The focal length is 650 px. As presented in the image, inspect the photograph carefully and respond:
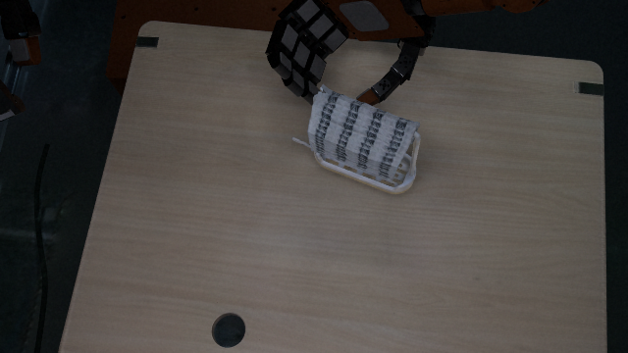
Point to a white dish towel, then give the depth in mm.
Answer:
(357,124), 871 mm

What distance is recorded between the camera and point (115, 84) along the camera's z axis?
1.530 metres

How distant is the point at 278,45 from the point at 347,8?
0.116 meters

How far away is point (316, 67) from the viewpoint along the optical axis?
1.016 metres

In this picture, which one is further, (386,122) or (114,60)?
(114,60)

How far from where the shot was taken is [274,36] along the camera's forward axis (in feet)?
3.179

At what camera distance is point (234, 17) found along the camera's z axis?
1.537 metres

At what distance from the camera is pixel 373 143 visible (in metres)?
0.879

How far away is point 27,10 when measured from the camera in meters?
0.721

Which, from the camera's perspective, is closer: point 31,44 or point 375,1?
point 31,44

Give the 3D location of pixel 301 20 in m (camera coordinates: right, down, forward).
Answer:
(-0.019, -0.239, 0.985)

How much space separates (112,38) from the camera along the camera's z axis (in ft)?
5.027

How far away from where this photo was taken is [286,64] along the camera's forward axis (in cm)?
94.3

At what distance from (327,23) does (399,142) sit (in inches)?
10.02

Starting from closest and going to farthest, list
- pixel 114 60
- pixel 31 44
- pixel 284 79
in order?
1. pixel 31 44
2. pixel 284 79
3. pixel 114 60

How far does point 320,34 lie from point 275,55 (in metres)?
0.102

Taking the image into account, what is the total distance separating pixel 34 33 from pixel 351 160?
0.450 m

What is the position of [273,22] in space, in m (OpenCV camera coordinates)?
(-0.096, -0.366, 1.528)
